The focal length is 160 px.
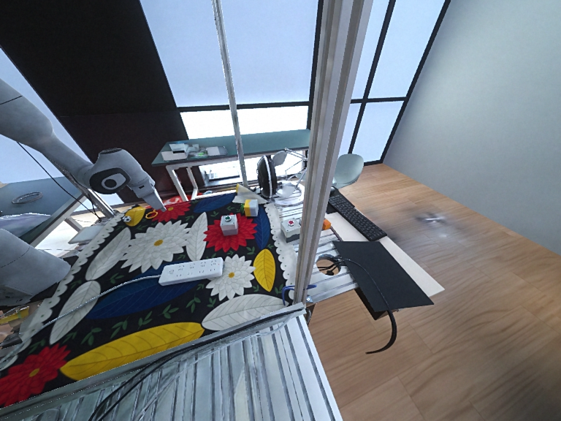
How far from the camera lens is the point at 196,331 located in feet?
1.674

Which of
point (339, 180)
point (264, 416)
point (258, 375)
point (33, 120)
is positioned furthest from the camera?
point (339, 180)

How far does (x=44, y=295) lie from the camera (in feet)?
1.840

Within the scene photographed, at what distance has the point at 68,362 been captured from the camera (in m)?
0.458

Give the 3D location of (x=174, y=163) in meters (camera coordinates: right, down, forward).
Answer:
(-0.963, -0.430, 1.483)

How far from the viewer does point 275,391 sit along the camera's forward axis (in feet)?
1.204

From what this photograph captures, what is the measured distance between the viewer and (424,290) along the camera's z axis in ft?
1.971

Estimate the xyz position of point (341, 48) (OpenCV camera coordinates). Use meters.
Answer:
(0.055, -0.145, 0.146)

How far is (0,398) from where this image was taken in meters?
0.400

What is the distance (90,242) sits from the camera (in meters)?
0.761

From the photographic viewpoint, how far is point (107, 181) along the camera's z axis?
22.87 inches

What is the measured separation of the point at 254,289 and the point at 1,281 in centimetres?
78.7

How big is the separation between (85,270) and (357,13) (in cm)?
107.9

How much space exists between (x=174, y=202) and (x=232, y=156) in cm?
118.1

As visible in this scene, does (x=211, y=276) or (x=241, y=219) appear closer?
(x=211, y=276)

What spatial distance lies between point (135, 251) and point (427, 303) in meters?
1.185

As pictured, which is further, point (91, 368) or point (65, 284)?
point (65, 284)
